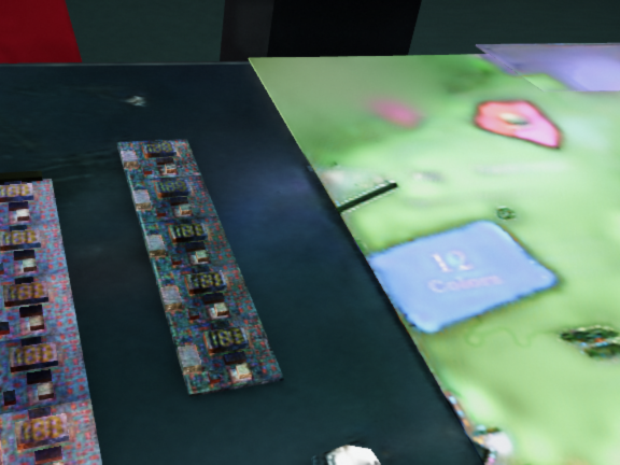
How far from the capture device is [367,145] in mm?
370

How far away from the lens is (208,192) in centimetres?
32.2

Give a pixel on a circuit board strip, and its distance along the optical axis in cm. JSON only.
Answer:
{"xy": [3, 290], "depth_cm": 25.9}

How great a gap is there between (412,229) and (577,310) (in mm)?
73

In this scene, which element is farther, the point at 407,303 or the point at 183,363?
the point at 407,303

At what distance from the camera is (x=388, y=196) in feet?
1.11

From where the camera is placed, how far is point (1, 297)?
25.9 centimetres

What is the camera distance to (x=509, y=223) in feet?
1.11

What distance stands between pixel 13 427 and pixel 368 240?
0.490 ft

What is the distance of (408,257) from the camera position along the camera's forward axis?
0.31 m

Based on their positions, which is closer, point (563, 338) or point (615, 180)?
point (563, 338)

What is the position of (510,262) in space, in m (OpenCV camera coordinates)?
(0.082, 0.012, 0.315)

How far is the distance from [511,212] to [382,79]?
124 millimetres

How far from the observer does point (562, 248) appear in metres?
0.33

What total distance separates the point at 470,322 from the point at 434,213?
0.216 ft

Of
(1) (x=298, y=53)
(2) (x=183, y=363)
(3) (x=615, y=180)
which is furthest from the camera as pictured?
(1) (x=298, y=53)

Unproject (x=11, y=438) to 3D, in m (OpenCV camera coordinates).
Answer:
(-0.083, 0.057, 0.218)

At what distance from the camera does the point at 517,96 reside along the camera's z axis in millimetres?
440
